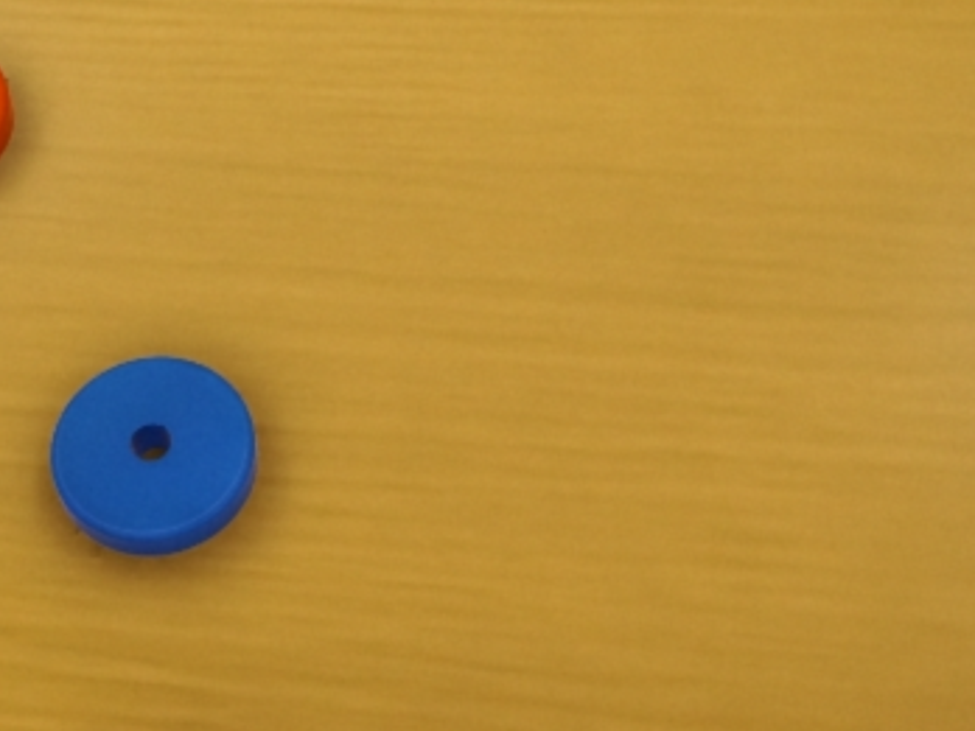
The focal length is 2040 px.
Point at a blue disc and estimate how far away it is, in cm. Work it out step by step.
Pixel: (82, 463)
Endpoints: (62, 502), (248, 409)
Size in pixels = √((248 - 62)² + (502 - 409)²) = 208 px
Physical size ≈ 3.8 cm
Distance from the camera = focal length · physical size / size in pixels = 2040 · 3.8 / 208 = 37.3 cm
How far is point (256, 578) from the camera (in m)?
0.364
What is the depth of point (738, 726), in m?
0.338
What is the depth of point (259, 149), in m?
0.422
